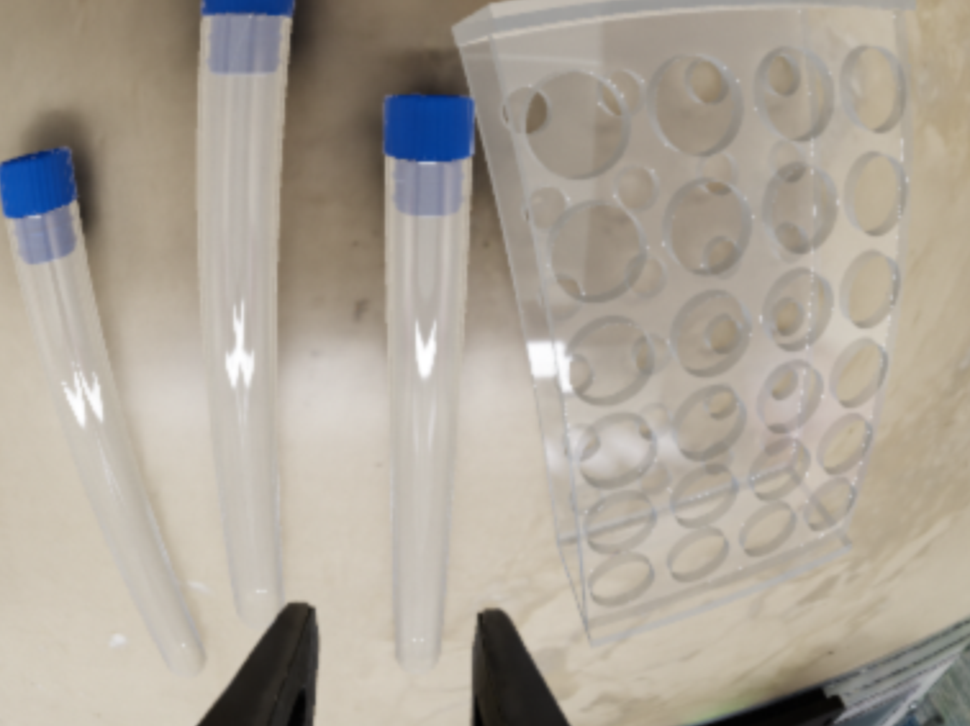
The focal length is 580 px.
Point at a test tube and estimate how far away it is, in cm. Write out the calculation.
Pixel: (432, 386)
Edges: (390, 415), (459, 415)
Span in the image = 459 - 390 = 69 px
Physical span ≈ 1.4 cm
Depth = focal length · physical span / span in the image = 580 · 1.4 / 69 = 11.8 cm
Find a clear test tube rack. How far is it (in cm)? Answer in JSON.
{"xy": [642, 550], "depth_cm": 11.2}
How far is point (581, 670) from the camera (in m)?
0.20
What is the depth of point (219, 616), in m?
0.17
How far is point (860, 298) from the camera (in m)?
0.12
